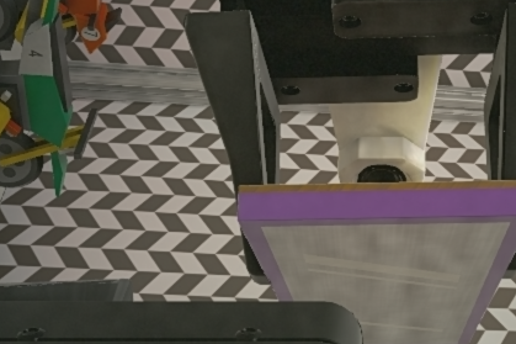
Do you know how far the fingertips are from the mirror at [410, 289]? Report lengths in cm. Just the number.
9.1
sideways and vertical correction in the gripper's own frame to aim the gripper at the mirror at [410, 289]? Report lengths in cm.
1.7 right, then 3.1 down
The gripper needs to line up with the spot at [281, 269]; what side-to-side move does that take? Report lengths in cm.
2.1 left
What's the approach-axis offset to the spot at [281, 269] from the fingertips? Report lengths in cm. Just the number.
6.3
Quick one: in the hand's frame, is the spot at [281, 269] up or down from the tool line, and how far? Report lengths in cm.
1.6 down
